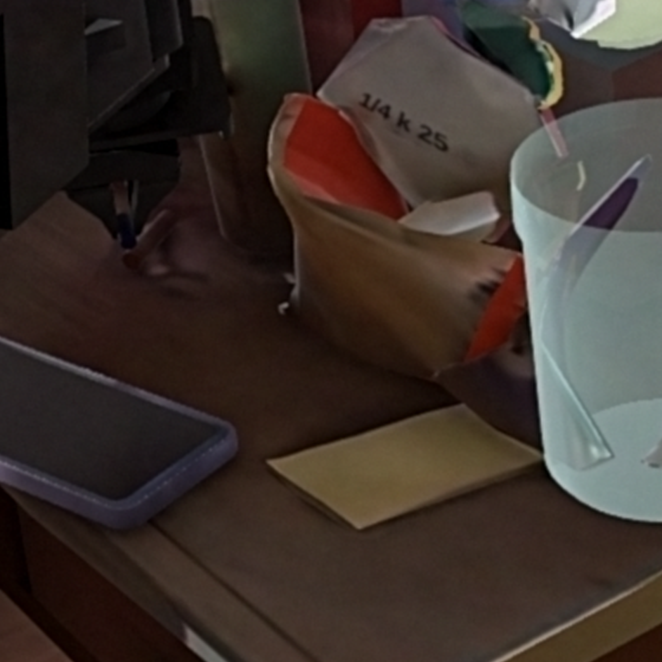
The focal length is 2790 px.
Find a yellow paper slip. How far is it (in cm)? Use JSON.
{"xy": [333, 470], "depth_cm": 120.5}
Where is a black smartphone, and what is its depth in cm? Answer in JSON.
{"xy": [12, 390], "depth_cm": 127.6}
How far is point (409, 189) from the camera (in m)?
1.289
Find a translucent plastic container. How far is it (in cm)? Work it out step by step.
Pixel: (612, 323)
Edges: (656, 98), (656, 521)
Apparent size = 521 - 98 = 423 px
Real size ~ 17.7 cm
Distance from the camera = focal length * real size / apparent size = 2790 * 17.7 / 423 = 116.7 cm
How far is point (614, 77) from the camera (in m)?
1.235
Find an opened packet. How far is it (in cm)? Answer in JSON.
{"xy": [437, 267], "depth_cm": 120.8}
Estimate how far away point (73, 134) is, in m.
0.974
